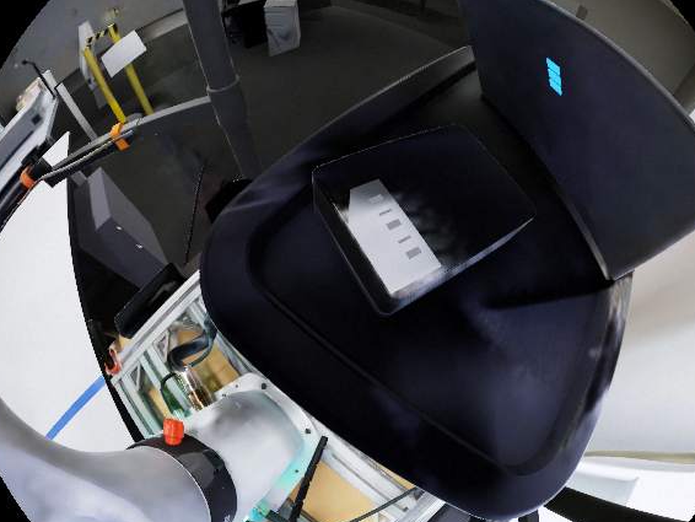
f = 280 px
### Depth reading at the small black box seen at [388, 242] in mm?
The depth is 178 mm.

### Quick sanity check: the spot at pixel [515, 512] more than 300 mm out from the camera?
No

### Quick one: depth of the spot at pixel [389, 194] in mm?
193 mm from the camera.

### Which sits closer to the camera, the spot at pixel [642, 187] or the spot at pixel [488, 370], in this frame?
That would be the spot at pixel [642, 187].

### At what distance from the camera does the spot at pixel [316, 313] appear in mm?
The camera is 212 mm from the spot at pixel [316, 313].

